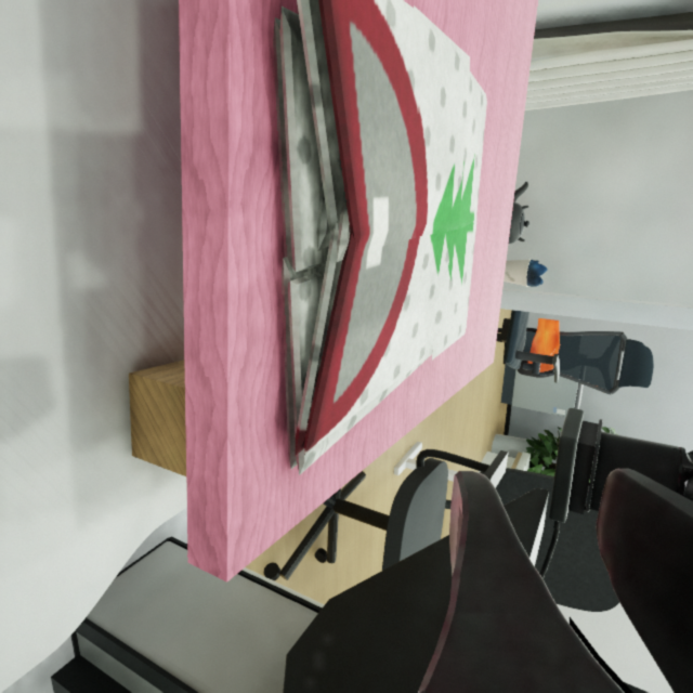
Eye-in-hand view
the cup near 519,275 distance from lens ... 150.6 cm.
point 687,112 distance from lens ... 138.3 cm.
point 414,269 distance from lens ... 22.9 cm.
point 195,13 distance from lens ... 14.2 cm.
